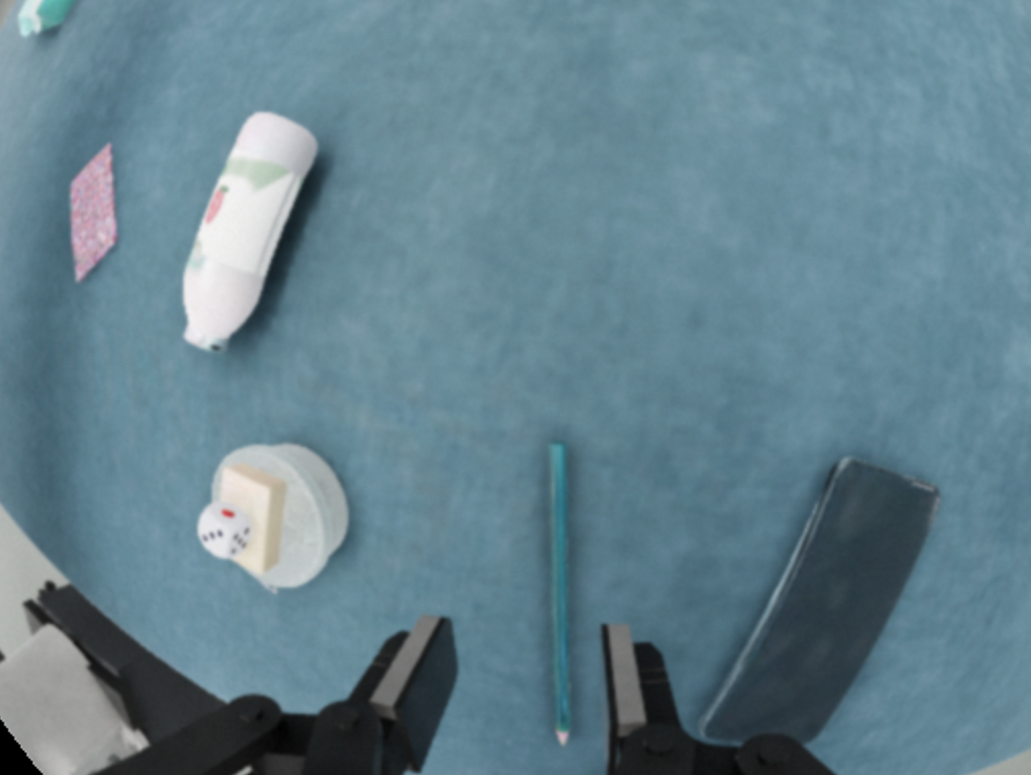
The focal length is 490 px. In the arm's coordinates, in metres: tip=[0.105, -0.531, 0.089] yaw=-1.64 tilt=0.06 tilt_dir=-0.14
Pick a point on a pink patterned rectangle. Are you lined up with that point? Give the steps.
Pink patterned rectangle: at (88, 207)
Where the gripper would land: (549, 529)
Gap right in the picture ~ -0.325 m
Gap up in the picture ~ 0.169 m
Picture right, in the arm's axes = (cos(yaw), sin(yaw)) = (cos(-1.64), sin(-1.64)) = (-0.069, -0.998)
Picture up, in the arm's axes = (-sin(yaw), cos(yaw)) = (0.998, -0.069)
Move = gap right * picture right + gap up * picture up = -0.325 * (-0.069, -0.998) + 0.169 * (0.998, -0.069) = (0.191, 0.313) m
Target = tip + move = (0.105, -0.531) + (0.191, 0.313) = (0.296, -0.218) m
Length of the move = sqrt(0.191**2 + 0.313**2) = 0.367 m
Lined up (within 0.02 m)? 0.367 >= 0.02, so no
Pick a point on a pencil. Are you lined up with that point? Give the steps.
Pencil: at (557, 519)
Where the gripper would land: (549, 529)
Gap right in the picture ~ 0.005 m
Gap up in the picture ~ 0.007 m
Picture right, in the arm's axes = (cos(yaw), sin(yaw)) = (cos(-1.64), sin(-1.64)) = (-0.069, -0.998)
Picture up, in the arm's axes = (-sin(yaw), cos(yaw)) = (0.998, -0.069)
Move = gap right * picture right + gap up * picture up = 0.005 * (-0.069, -0.998) + 0.007 * (0.998, -0.069) = (0.007, -0.005) m
Target = tip + move = (0.105, -0.531) + (0.007, -0.005) = (0.112, -0.536) m
Length of the move = sqrt(0.007**2 + (-0.005)**2) = 0.009 m
Lined up (within 0.02 m)? 0.009 < 0.02, so yes
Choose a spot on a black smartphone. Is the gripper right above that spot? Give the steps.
Black smartphone: at (848, 547)
Where the gripper would land: (549, 529)
Gap right in the picture ~ 0.138 m
Gap up in the picture ~ -0.016 m
Picture right, in the arm's axes = (cos(yaw), sin(yaw)) = (cos(-1.64), sin(-1.64)) = (-0.069, -0.998)
Picture up, in the arm's axes = (-sin(yaw), cos(yaw)) = (0.998, -0.069)
Move = gap right * picture right + gap up * picture up = 0.138 * (-0.069, -0.998) + (-0.016) * (0.998, -0.069) = (-0.025, -0.137) m
Target = tip + move = (0.105, -0.531) + (-0.025, -0.137) = (0.080, -0.668) m
Length of the move = sqrt((-0.025)**2 + (-0.137)**2) = 0.139 m
Lined up (within 0.02 m)? 0.139 >= 0.02, so no
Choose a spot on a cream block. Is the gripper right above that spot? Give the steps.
Cream block: at (269, 523)
Where the gripper would land: (549, 529)
Gap right in the picture ~ -0.110 m
Gap up in the picture ~ 0.006 m
Picture right, in the arm's axes = (cos(yaw), sin(yaw)) = (cos(-1.64), sin(-1.64)) = (-0.069, -0.998)
Picture up, in the arm's axes = (-sin(yaw), cos(yaw)) = (0.998, -0.069)
Move = gap right * picture right + gap up * picture up = -0.110 * (-0.069, -0.998) + 0.006 * (0.998, -0.069) = (0.014, 0.109) m
Target = tip + move = (0.105, -0.531) + (0.014, 0.109) = (0.119, -0.422) m
Length of the move = sqrt(0.014**2 + 0.109**2) = 0.110 m
Lined up (within 0.02 m)? 0.110 >= 0.02, so no
